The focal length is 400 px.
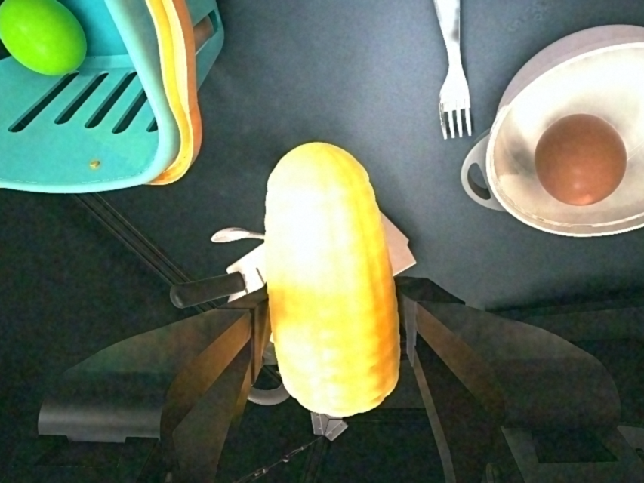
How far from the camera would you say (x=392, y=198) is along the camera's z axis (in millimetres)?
347

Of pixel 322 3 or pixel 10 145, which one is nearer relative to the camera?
pixel 322 3

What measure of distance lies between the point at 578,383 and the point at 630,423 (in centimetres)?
30.3

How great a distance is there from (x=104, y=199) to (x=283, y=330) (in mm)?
423

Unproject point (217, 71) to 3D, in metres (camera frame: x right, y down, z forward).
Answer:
(-0.081, -0.133, 0.316)

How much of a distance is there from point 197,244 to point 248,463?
0.32 m

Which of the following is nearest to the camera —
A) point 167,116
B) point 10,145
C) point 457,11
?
point 167,116

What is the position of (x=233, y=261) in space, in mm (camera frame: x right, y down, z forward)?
(-104, 24, 481)

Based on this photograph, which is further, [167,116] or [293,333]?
[167,116]

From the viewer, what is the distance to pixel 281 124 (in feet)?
1.08

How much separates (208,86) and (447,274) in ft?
0.89

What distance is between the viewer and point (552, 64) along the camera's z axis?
0.641ft

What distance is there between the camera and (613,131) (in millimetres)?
220

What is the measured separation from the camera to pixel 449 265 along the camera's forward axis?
1.245ft

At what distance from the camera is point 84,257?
457 mm

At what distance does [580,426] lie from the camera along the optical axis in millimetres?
64

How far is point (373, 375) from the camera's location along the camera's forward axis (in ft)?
0.39
